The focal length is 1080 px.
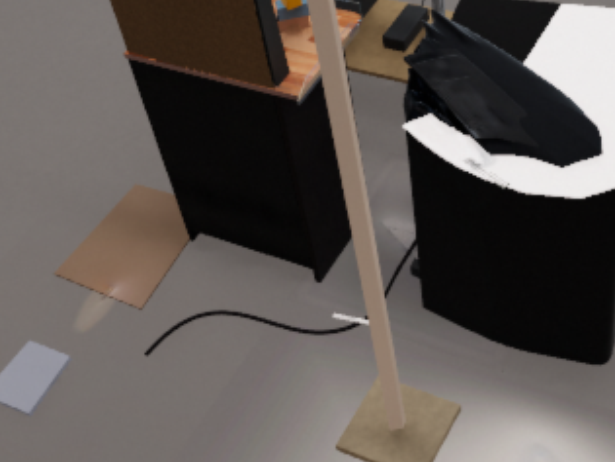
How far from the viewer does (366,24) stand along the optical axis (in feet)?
8.848

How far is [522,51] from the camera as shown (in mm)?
2024

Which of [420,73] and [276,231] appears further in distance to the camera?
[276,231]

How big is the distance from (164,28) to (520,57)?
2.159 feet

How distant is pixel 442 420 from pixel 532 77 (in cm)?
66.0

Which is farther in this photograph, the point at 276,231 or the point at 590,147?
the point at 276,231

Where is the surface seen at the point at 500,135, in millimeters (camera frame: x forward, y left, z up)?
(1834, -327, 162)

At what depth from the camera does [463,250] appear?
80.79 inches

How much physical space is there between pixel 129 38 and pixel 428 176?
0.634 m

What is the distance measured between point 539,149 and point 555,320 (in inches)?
15.84

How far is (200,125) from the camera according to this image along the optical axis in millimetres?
2176

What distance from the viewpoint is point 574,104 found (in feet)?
6.179

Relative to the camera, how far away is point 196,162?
89.59 inches

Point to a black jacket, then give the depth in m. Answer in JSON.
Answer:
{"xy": [448, 77], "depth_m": 1.938}

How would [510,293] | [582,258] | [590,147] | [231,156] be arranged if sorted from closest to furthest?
1. [590,147]
2. [582,258]
3. [510,293]
4. [231,156]

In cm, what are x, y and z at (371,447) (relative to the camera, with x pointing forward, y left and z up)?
(203.0, -12.1, -40.8)

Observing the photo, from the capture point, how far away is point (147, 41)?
207.4 cm

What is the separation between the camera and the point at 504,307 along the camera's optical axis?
2.088m
